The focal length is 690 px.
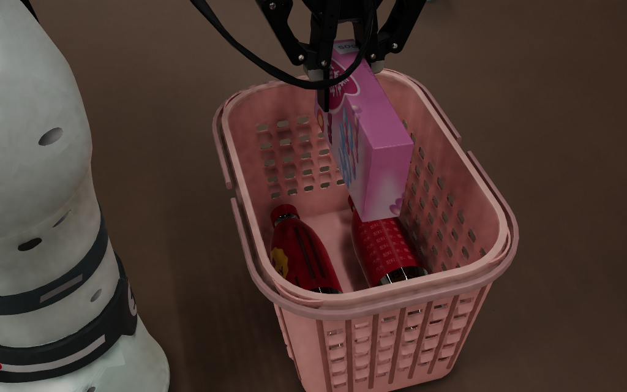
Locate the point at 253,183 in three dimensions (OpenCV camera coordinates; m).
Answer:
(-0.063, -0.013, 0.719)

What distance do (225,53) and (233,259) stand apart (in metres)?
0.422

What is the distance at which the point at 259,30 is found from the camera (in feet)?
3.588

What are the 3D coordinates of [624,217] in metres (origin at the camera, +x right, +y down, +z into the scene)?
(0.346, 0.024, 0.767)

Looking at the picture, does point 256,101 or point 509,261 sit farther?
point 256,101

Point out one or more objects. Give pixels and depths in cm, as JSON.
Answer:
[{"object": "small pink package", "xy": [354, 113], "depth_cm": 50.2}, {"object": "pink plastic basket", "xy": [392, 367], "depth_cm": 57.4}]

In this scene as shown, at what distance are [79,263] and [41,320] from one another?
0.048 metres

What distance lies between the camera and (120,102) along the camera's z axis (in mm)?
957

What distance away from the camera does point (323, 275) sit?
25.18 inches

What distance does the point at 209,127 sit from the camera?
90.9cm

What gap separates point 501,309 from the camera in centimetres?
67.9

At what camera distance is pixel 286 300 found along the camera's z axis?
479 millimetres

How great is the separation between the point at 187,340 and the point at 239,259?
111 mm

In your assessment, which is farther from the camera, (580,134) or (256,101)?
(580,134)

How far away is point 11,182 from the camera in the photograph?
310 millimetres

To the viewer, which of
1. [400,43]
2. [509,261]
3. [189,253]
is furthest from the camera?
[189,253]

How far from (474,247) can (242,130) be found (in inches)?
10.02

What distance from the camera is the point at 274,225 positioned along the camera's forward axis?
726 millimetres
